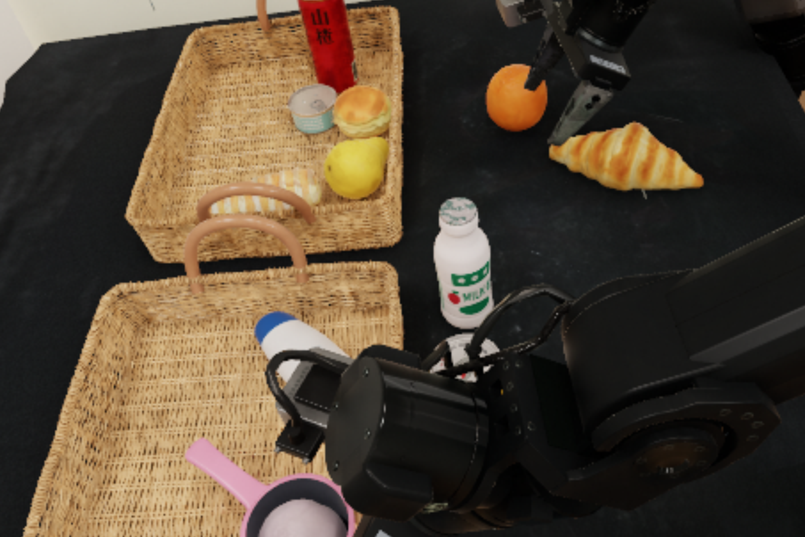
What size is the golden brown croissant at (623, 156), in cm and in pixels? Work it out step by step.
Physical size ≈ 13.8 cm
Opposite edges: (549, 156), (680, 156)
Size in the image = 680 - 549 = 131 px
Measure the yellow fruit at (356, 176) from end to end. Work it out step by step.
Physical size ≈ 6.4 cm
Opposite edges: (356, 138), (356, 198)
Size in the image = 198 - 138 = 60 px
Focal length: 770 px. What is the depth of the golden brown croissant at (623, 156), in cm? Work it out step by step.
Distance = focal length × physical size / size in the image = 770 × 13.8 / 131 = 81.1 cm
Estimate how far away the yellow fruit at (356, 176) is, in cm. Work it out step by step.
Distance = focal length × physical size / size in the image = 770 × 6.4 / 60 = 82.1 cm
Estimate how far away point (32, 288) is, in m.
0.845
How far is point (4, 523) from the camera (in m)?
0.659
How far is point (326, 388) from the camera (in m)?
0.399
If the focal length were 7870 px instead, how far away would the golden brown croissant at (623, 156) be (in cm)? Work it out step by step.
Distance = focal length × physical size / size in the image = 7870 × 13.8 / 131 = 829.1 cm
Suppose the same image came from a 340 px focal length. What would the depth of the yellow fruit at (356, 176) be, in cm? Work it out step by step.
Distance = focal length × physical size / size in the image = 340 × 6.4 / 60 = 36.3 cm
